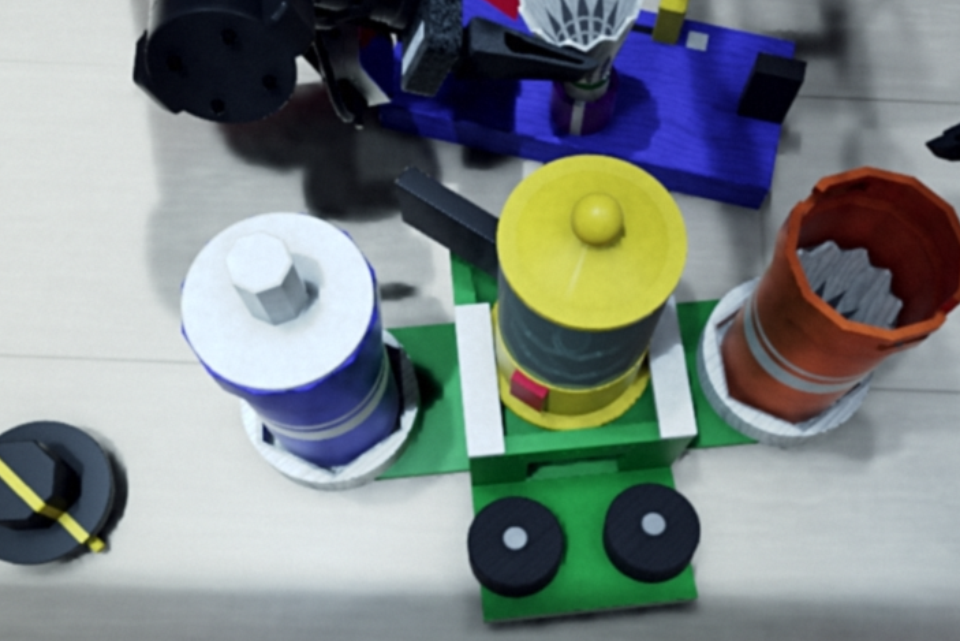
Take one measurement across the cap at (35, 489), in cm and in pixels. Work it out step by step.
Physical size ≈ 7.8 cm
Edges: (22, 423), (50, 561)
Size in pixels = √((50 - 22)² + (561 - 423)²) = 141 px
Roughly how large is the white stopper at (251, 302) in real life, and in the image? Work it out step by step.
Physical size ≈ 7.8 cm
Edges: (181, 302), (374, 302)
Size in pixels = 374 - 181 = 193 px
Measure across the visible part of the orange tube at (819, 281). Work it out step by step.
Physical size ≈ 7.1 cm
Edges: (775, 243), (898, 351)
Size in pixels = √((898 - 775)² + (351 - 243)²) = 164 px
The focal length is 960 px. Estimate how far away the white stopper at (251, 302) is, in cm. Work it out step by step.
Depth = focal length · physical size / size in pixels = 960 · 7.8 / 193 = 38.8 cm
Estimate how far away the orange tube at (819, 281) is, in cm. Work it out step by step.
Depth = focal length · physical size / size in pixels = 960 · 7.1 / 164 = 41.6 cm
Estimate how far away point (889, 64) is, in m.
0.630
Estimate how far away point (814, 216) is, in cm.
44.9
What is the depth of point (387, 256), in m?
0.580
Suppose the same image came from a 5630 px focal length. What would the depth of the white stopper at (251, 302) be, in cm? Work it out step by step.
Depth = focal length · physical size / size in pixels = 5630 · 7.8 / 193 = 227.5 cm
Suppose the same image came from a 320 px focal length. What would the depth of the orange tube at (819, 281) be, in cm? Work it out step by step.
Depth = focal length · physical size / size in pixels = 320 · 7.1 / 164 = 13.9 cm
